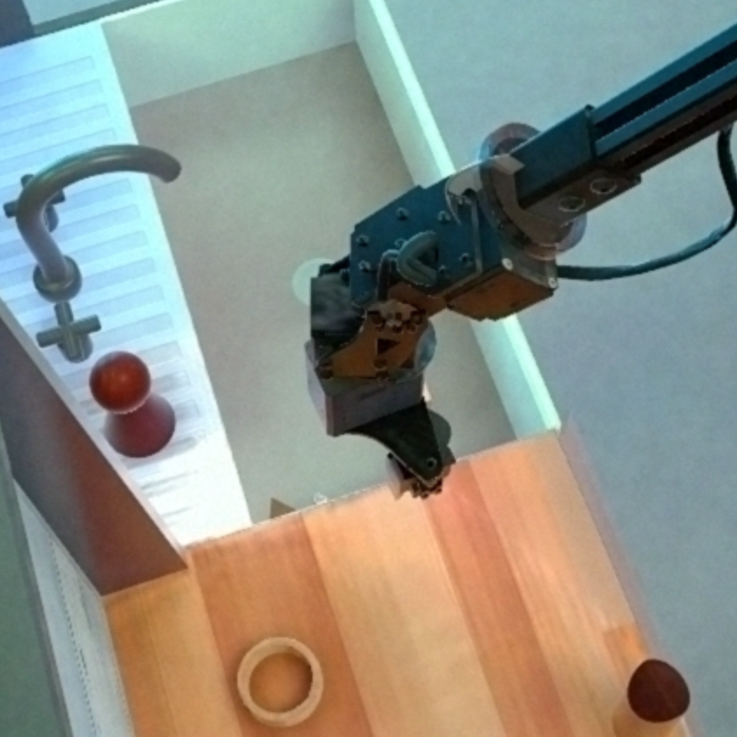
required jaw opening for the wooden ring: 40 millimetres
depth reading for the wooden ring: 723 millimetres
